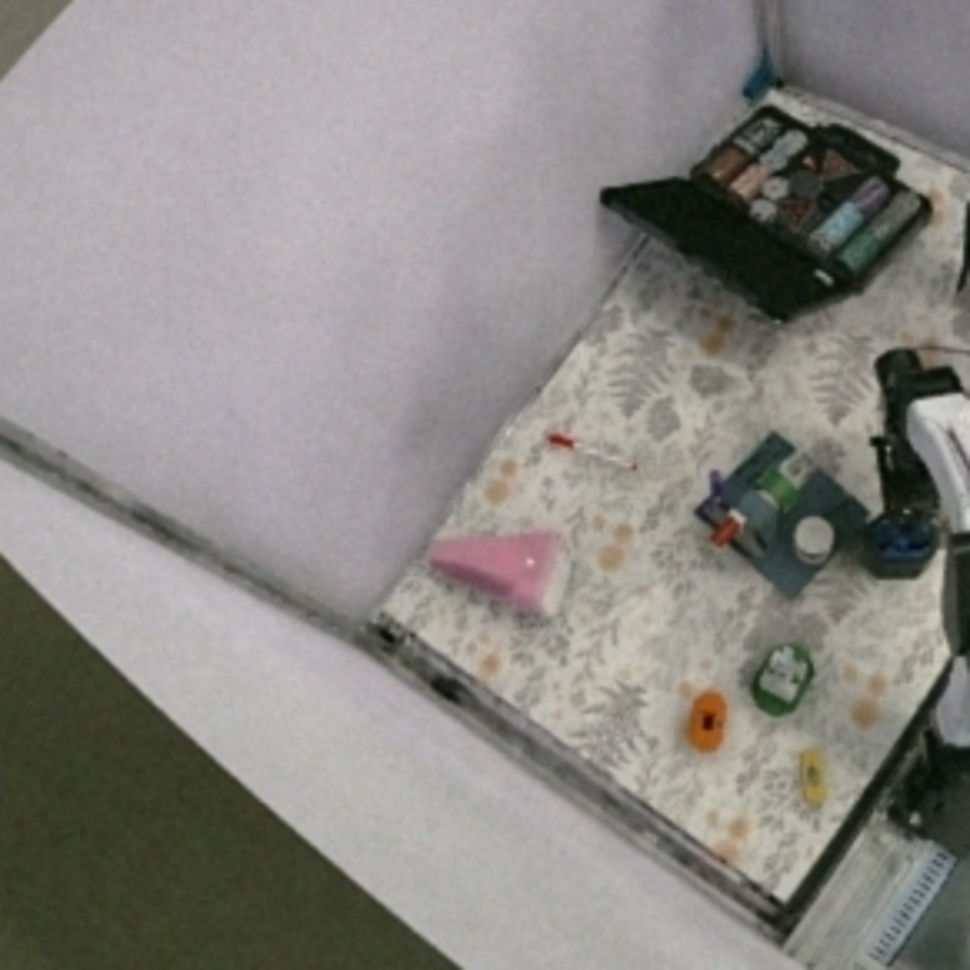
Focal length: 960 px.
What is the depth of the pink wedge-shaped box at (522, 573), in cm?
135.1
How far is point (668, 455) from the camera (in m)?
1.337
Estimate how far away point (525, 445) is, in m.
1.405
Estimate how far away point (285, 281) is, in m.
0.906
